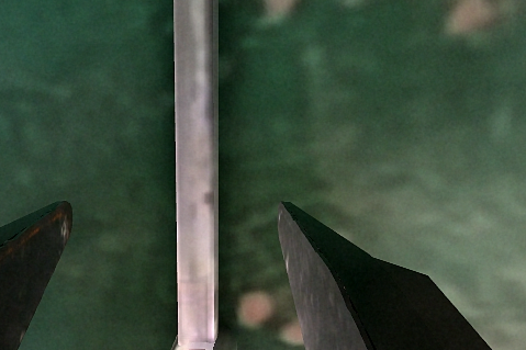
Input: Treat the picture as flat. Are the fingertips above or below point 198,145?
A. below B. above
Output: A
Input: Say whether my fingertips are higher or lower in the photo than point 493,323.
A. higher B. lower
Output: A
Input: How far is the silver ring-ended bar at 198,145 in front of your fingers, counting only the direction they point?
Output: 0.7 in.
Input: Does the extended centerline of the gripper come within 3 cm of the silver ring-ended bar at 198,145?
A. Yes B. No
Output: A
